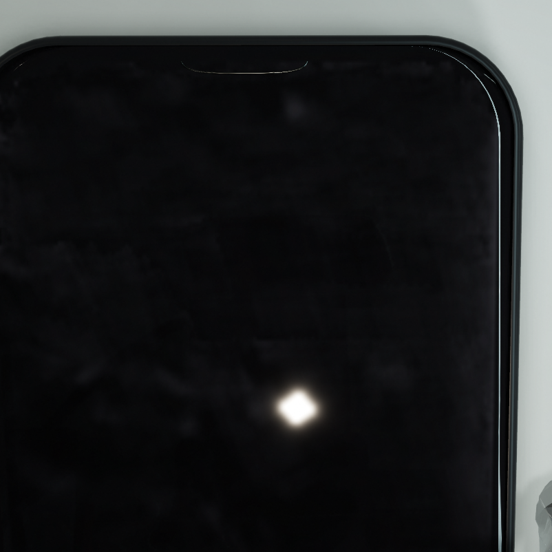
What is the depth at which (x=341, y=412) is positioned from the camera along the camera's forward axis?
0.340 ft

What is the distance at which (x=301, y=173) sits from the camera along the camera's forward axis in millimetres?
103

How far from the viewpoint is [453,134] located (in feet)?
0.33

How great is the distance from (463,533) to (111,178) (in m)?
0.07

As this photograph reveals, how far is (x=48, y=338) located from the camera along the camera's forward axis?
104 millimetres

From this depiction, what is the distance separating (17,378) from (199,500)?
0.107ft

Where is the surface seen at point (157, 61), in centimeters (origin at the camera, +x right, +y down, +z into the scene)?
(-1.7, -3.0, 10.3)

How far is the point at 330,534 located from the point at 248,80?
6.9 centimetres

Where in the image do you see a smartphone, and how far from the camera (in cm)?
(221,457), 10.4 cm

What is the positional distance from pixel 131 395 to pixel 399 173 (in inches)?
2.03

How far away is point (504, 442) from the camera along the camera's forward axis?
0.10 meters

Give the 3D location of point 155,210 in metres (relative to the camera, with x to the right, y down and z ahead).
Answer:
(-0.017, -0.009, 0.103)

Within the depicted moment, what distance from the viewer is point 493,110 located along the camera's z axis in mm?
101

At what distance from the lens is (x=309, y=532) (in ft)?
0.34

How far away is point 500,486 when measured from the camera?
10.3 centimetres
